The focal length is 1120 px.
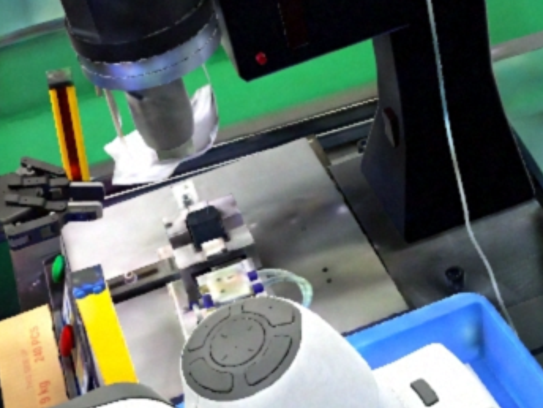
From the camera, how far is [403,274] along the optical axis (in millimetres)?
1301

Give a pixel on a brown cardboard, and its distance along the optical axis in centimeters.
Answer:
(11, 345), 144.1 centimeters

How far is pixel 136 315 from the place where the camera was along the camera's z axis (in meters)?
1.32

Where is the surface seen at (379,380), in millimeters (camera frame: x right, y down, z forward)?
(66, 107, 691)

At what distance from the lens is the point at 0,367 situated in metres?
1.42

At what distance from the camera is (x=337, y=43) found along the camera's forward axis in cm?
116.1

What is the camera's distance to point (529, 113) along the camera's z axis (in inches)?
58.17

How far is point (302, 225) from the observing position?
1381 mm

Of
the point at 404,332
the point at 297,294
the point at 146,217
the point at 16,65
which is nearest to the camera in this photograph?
the point at 404,332

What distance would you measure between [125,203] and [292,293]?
305 mm

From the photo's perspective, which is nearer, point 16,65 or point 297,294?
point 297,294

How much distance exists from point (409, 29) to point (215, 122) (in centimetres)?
23.4

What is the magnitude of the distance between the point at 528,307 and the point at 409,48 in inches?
13.11

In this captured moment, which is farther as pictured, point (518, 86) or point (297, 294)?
point (518, 86)

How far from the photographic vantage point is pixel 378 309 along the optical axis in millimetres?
1253

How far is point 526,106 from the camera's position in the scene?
4.884 feet

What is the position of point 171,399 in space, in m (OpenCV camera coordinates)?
(-0.109, 0.211, 1.218)

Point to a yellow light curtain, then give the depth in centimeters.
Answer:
[100, 317], 106.9 centimeters

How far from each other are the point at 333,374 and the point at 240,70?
59.8 centimetres
